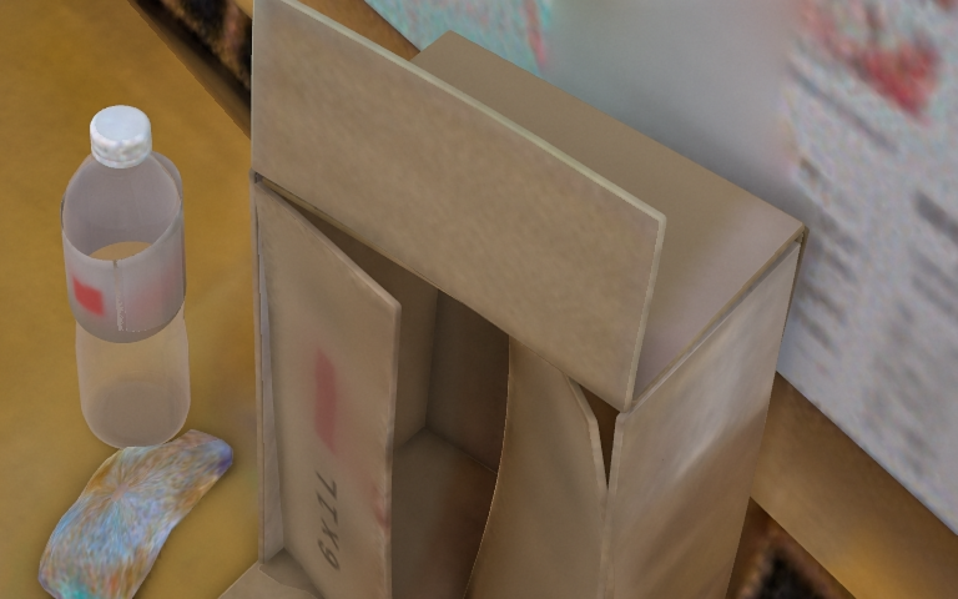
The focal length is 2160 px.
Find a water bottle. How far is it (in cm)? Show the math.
Location: (129, 265)
Edge pixels: (68, 302), (185, 297)
Span in the image = √((185 − 68)² + (302 − 297)²) = 117 px
True span ≈ 6.4 cm
Distance from the camera = focal length × true span / span in the image = 2160 × 6.4 / 117 = 118.2 cm
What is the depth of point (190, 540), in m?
1.21
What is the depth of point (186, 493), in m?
1.23
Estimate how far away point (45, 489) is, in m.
1.23
